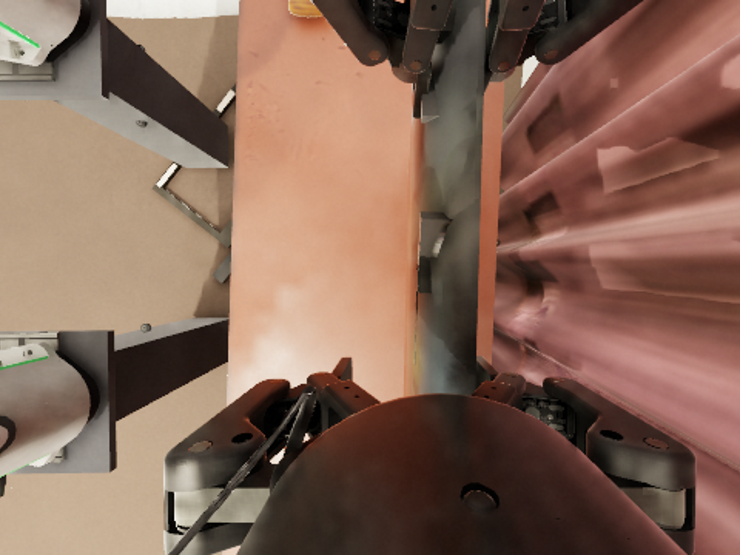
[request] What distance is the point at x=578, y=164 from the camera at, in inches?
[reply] 13.1 inches
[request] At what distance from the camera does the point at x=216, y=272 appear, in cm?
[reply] 98.7 centimeters
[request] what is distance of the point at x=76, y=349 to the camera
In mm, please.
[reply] 534 millimeters
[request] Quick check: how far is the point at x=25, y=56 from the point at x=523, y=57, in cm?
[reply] 72.1 centimeters
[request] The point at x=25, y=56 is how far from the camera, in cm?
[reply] 49.8 centimeters
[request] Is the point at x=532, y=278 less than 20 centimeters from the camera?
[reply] no
